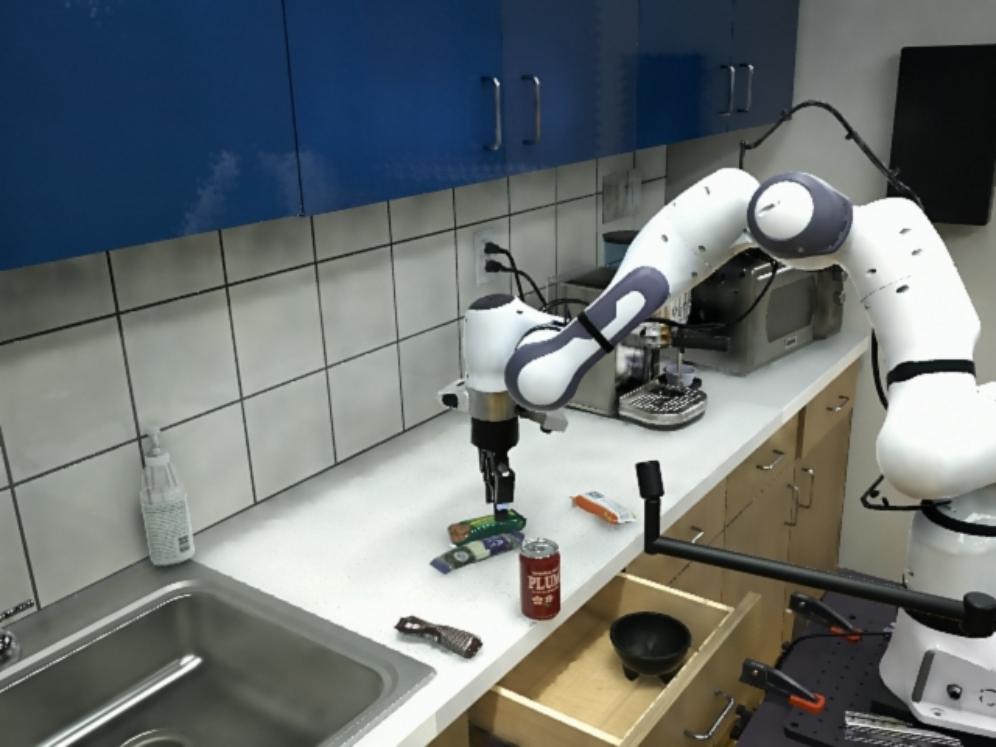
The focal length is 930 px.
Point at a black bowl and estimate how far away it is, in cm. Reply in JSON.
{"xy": [666, 649], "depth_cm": 145.2}
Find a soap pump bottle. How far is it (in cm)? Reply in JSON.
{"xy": [179, 547], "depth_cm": 147.1}
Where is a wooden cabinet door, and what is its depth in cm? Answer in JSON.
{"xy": [768, 511], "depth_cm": 216.9}
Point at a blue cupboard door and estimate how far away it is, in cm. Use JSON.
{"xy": [593, 45], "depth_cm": 164.9}
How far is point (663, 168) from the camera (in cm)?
276.1
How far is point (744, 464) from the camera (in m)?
1.986
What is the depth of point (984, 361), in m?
2.403
